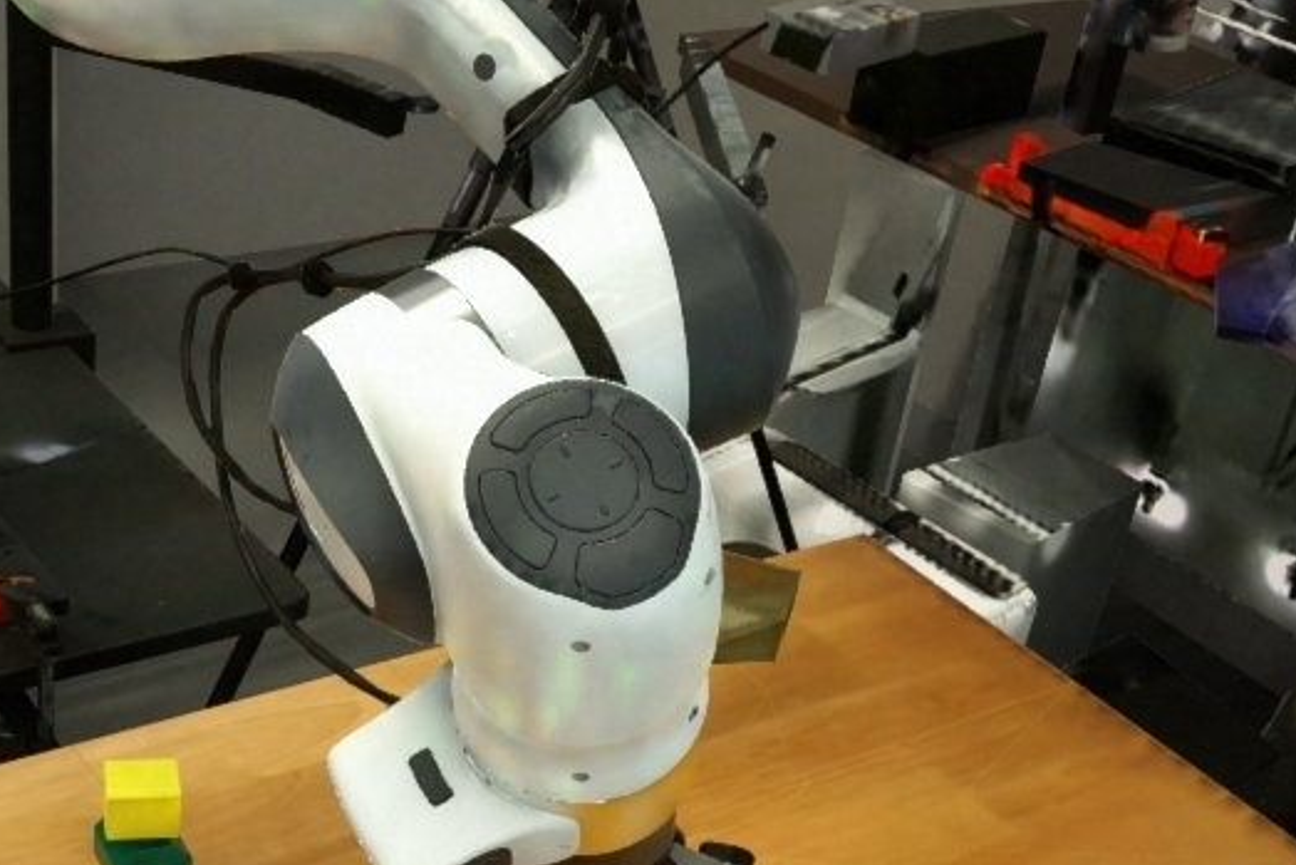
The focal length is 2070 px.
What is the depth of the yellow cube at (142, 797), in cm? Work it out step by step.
Real span ≈ 3.6 cm
Edge pixels: (142, 760), (142, 837)
Span in pixels = 837 - 760 = 77 px
Distance from the camera = focal length × real span / span in pixels = 2070 × 3.6 / 77 = 96.8 cm
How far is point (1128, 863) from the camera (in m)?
1.182
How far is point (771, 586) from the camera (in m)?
0.783
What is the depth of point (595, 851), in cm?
72.7
